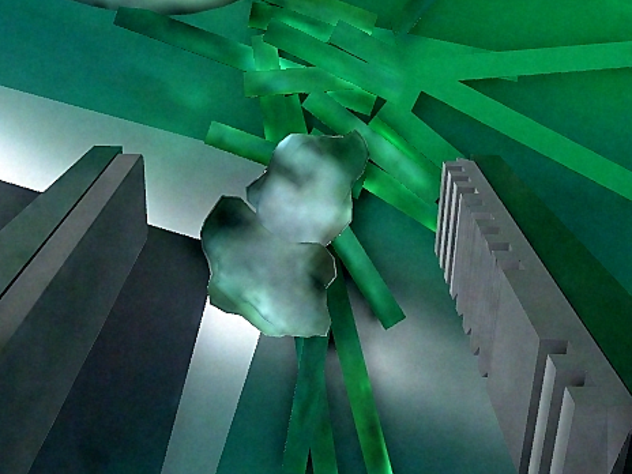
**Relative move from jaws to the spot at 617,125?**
Right: 4.7 centimeters, up: 0.5 centimeters and forward: 1.9 centimeters

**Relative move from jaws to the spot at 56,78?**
Left: 3.6 centimeters, up: 1.1 centimeters and forward: 2.1 centimeters

